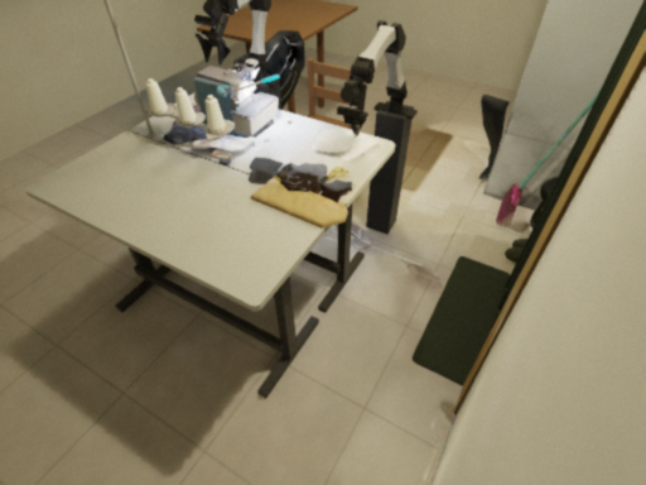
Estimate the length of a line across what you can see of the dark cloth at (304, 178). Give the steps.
Real size ~ 17.8 cm
Endpoints: (280, 178), (326, 178)
Apparent size = 326 - 280 = 46 px
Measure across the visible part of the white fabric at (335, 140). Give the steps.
Real size ~ 18.1 cm
Endpoints: (314, 140), (355, 140)
Apparent size = 355 - 314 = 41 px
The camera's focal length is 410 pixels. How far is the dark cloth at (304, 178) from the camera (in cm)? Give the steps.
Depth = focal length * real size / apparent size = 410 * 17.8 / 46 = 158.7 cm
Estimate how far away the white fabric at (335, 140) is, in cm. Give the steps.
Depth = focal length * real size / apparent size = 410 * 18.1 / 41 = 181.0 cm
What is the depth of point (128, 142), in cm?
176.4
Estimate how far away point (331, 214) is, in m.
1.383
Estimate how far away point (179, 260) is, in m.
1.265
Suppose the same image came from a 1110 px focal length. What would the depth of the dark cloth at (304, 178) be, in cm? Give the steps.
Depth = focal length * real size / apparent size = 1110 * 17.8 / 46 = 429.5 cm
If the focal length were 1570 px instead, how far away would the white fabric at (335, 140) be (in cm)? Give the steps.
Depth = focal length * real size / apparent size = 1570 * 18.1 / 41 = 693.1 cm
